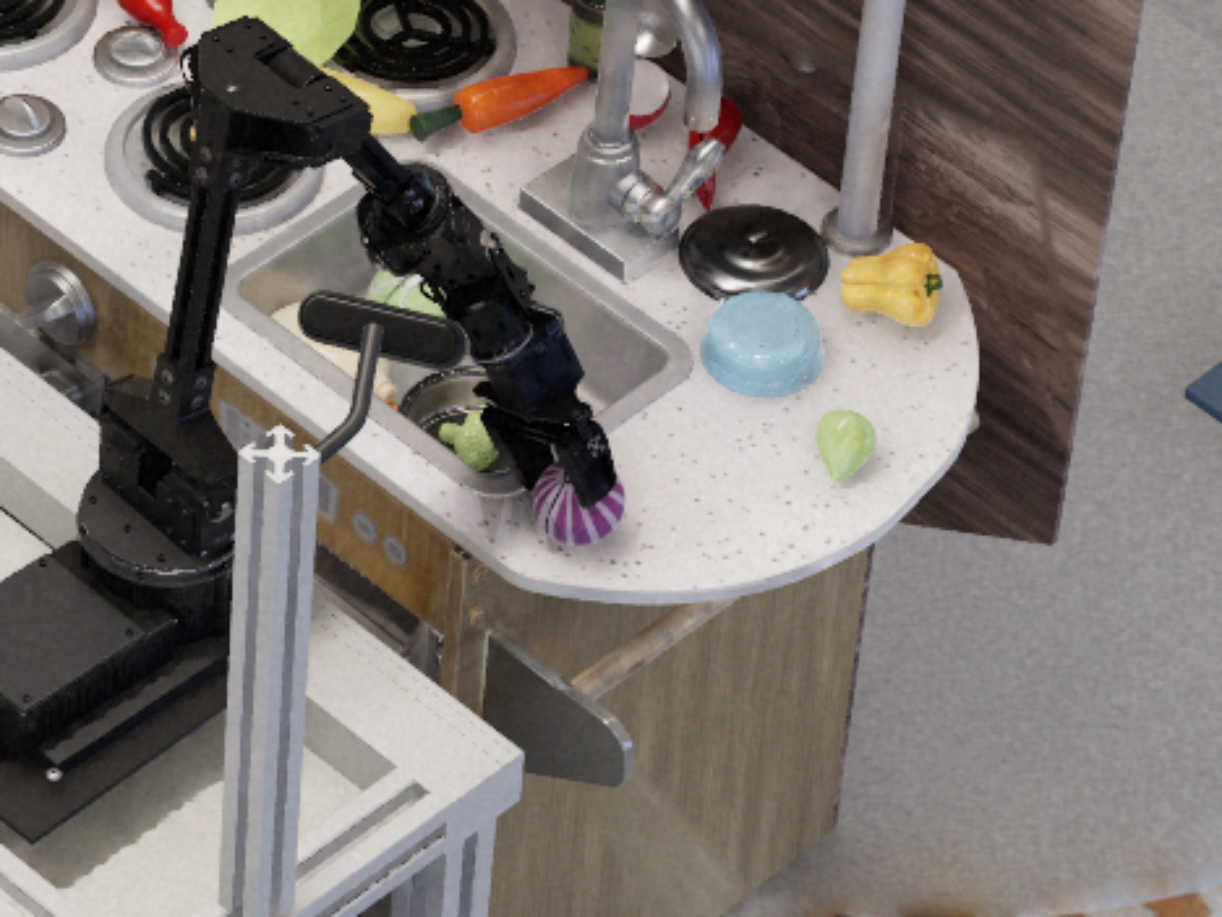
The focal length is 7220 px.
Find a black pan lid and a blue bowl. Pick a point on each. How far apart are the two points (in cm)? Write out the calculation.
Black pan lid: at (771, 262), depth: about 449.0 cm
Blue bowl: at (740, 353), depth: about 441.3 cm
Gap in the image plane: about 6.0 cm
Depth gap = 449.0 - 441.3 = 7.7 cm
Distance = sqrt(gap in the image plane^2 + depth gap^2) = sqrt(6.0^2 + 7.7^2) = 9.8 cm
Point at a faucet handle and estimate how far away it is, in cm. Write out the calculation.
Pixel: (659, 202)
Edge pixels: (641, 224), (702, 141)
Size in pixels = sqrt((702 - 641)^2 + (224 - 141)^2) = 103 px
Real size: about 6.4 cm
Depth = focal length * real size / size in pixels = 7220 * 6.4 / 103 = 448.6 cm
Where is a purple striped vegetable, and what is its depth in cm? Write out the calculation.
Pixel: (588, 529)
Edge pixels: (533, 495), (621, 518)
Size in pixels = sqrt((621 - 533)^2 + (518 - 495)^2) = 91 px
Real size: about 5.4 cm
Depth = focal length * real size / size in pixels = 7220 * 5.4 / 91 = 428.4 cm
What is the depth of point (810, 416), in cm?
441.3
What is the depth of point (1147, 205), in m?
5.39
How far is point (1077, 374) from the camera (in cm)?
448.1
